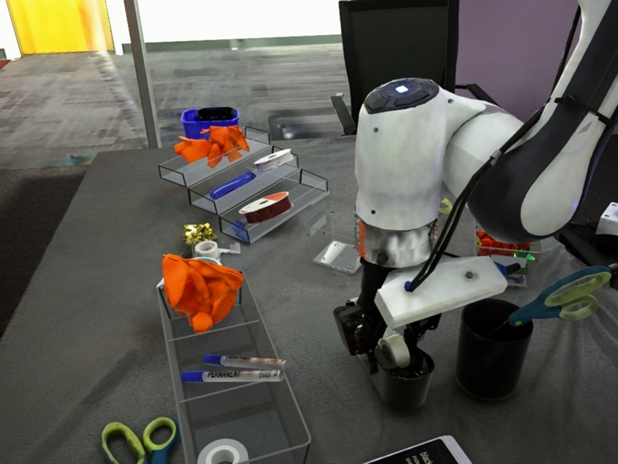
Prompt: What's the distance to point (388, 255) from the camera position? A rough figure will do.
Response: 58 cm

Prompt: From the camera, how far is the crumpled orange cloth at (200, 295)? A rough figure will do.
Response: 81 cm

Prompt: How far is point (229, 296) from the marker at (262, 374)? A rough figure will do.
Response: 19 cm

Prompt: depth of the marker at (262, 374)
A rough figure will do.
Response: 67 cm

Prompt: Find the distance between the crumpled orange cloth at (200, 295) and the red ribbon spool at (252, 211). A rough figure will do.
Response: 26 cm

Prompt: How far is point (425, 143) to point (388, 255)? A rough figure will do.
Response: 13 cm

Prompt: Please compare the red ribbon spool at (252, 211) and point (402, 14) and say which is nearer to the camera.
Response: the red ribbon spool at (252, 211)

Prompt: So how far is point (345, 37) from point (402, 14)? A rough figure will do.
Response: 24 cm

